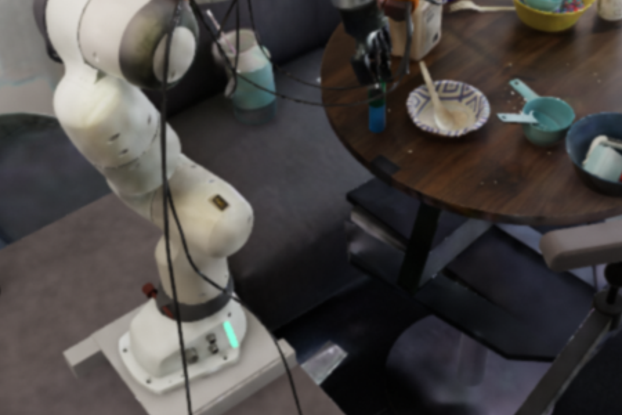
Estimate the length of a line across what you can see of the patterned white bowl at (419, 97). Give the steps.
Physical size ≈ 14.6 cm
Opposite edges: (407, 108), (489, 108)
Size in the image = 489 - 407 = 82 px
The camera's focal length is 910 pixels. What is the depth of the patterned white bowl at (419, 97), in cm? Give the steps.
Depth = focal length * physical size / size in the image = 910 * 14.6 / 82 = 162.0 cm
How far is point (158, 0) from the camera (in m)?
1.03
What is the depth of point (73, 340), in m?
1.66
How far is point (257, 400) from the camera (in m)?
1.56
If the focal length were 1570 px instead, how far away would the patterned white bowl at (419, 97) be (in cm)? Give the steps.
Depth = focal length * physical size / size in the image = 1570 * 14.6 / 82 = 279.5 cm
